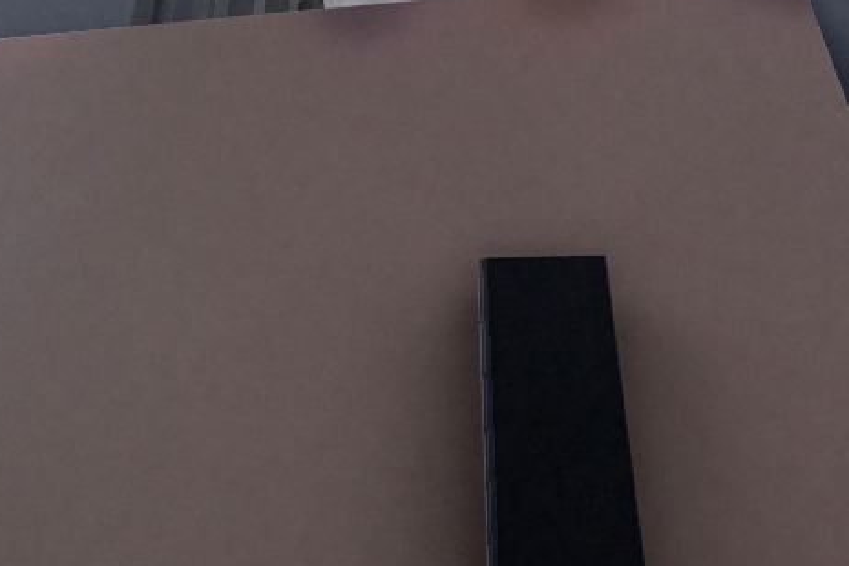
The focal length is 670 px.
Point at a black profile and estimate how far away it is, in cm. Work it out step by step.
Pixel: (552, 439)
Endpoints: (485, 511), (636, 506)
Apparent size = √((636 − 485)² + (511 − 506)²) = 151 px
Physical size ≈ 3.9 cm
Depth = focal length × physical size / apparent size = 670 × 3.9 / 151 = 17.3 cm
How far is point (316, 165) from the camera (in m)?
0.261
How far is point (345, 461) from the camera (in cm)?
21.0
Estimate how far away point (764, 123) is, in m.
0.245
